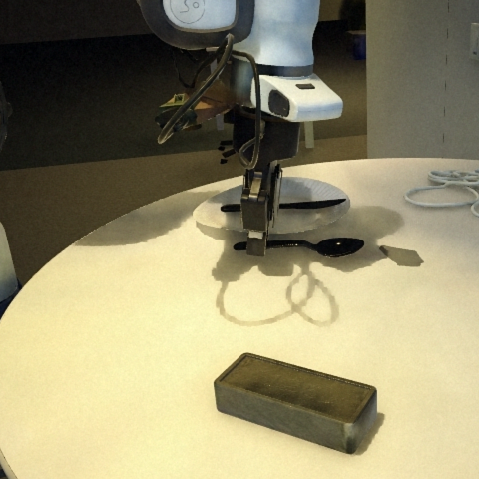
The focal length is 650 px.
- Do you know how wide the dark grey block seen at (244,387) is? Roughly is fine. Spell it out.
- six centimetres
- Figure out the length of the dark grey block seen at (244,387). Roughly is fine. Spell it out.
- thirteen centimetres
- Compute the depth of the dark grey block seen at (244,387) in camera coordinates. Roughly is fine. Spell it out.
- fifty-two centimetres
